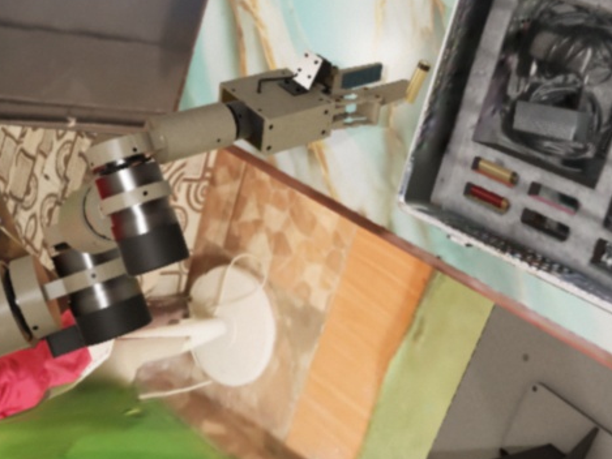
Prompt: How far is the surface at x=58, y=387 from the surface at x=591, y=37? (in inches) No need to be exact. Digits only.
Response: 55

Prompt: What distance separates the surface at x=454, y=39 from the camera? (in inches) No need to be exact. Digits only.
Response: 40

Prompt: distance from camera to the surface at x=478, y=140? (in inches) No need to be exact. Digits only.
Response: 41

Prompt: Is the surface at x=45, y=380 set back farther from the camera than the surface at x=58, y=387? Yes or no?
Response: No.

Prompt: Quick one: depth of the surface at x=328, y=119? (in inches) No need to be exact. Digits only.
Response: 40

